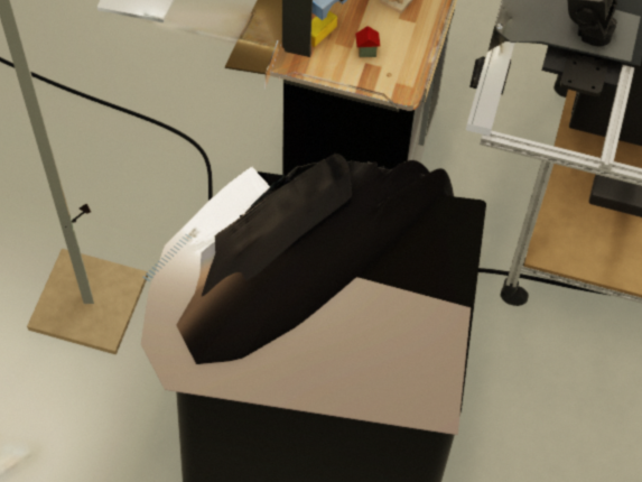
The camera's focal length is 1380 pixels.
### distance from camera to the black jacket seen at 257,271?
2.13m.

### What's the depth of point 199,479 in this frame?
2.41m.

### please estimate depth for the bin seen at 361,446
2.16m.

